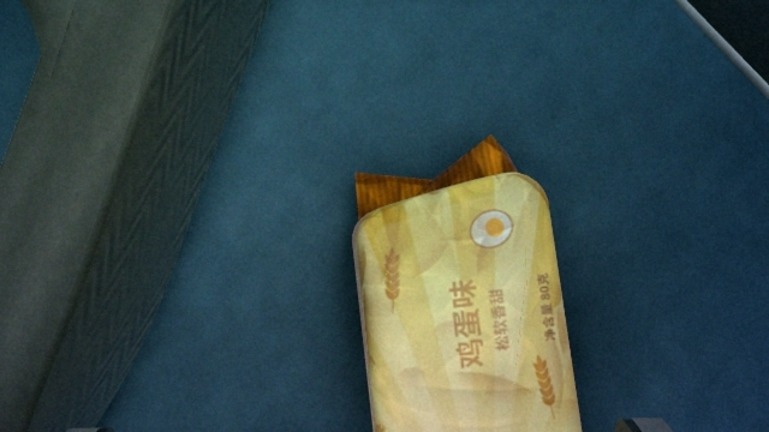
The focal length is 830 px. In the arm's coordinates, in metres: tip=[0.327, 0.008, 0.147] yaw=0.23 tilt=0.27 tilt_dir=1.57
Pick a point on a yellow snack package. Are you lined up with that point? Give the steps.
Yellow snack package: at (448, 243)
Going straight down, the gripper lands at: (345, 388)
Error right in the image: about 0.029 m
Error up in the image: about 0.044 m
Image right, in the arm's axes = (cos(yaw), sin(yaw)) = (cos(0.23), sin(0.23)) = (0.974, 0.228)
Image up, in the arm's axes = (-sin(yaw), cos(yaw)) = (-0.228, 0.974)
Move = error right * image right + error up * image up = 0.029 * (0.974, 0.228) + 0.044 * (-0.228, 0.974) = (0.018, 0.049) m
New position = tip + move = (0.327, 0.008) + (0.018, 0.049) = (0.345, 0.057) m
Distance to move = sqrt(0.018^2 + 0.049^2) = 0.052 m
Lined up (within 0.02 m)? 0.052 >= 0.02, so no
